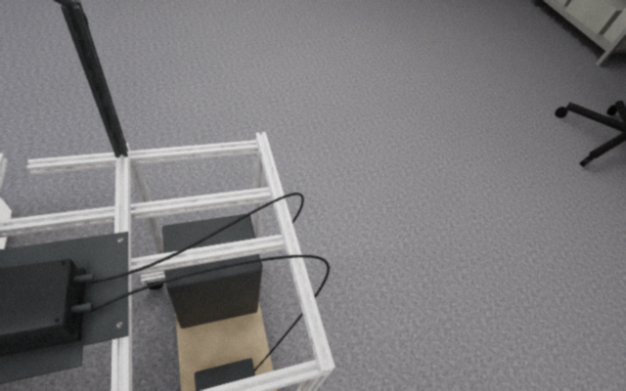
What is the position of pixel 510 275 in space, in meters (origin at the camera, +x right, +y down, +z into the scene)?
(0.713, 0.288, 1.364)

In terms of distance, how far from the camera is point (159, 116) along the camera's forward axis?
5.155 feet

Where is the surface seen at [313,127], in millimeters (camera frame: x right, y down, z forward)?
(2, -303, 1680)

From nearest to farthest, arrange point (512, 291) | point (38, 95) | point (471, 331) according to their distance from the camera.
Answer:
point (471, 331) → point (512, 291) → point (38, 95)

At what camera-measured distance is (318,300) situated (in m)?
1.190

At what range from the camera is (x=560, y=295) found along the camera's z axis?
134.4 cm

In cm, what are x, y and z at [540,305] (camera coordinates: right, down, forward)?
(78.8, 38.2, 130.7)

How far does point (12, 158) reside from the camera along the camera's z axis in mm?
1332

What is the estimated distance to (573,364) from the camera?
47.05 inches

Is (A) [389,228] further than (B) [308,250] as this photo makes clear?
Yes

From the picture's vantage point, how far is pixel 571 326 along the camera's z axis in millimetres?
1275

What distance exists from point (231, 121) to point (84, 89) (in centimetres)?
63.3

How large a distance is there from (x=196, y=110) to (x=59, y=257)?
3.897 feet

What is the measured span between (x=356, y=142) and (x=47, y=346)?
1.378 metres

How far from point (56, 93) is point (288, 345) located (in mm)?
1391

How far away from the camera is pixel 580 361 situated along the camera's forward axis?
1.205 metres

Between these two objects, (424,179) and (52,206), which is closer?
(52,206)

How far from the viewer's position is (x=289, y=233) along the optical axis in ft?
2.082

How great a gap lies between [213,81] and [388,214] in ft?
3.350

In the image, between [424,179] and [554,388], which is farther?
[424,179]

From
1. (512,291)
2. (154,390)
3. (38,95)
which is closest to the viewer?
(154,390)

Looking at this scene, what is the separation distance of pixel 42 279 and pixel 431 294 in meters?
1.111

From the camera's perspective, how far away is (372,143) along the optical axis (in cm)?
167.8
